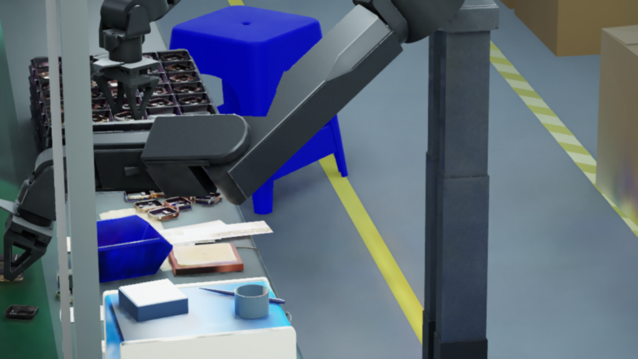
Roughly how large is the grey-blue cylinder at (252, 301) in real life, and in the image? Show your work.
True size ≈ 4.5 cm
Edges: (235, 301), (269, 301)
Apparent size = 269 - 235 = 34 px
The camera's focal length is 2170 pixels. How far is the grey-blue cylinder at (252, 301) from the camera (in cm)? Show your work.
Depth = focal length * true size / apparent size = 2170 * 4.5 / 34 = 287.2 cm
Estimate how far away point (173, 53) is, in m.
4.089
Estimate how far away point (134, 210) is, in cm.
360.6
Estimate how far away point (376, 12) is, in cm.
317.0
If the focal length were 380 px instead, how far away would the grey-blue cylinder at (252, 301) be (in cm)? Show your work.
Depth = focal length * true size / apparent size = 380 * 4.5 / 34 = 50.3 cm
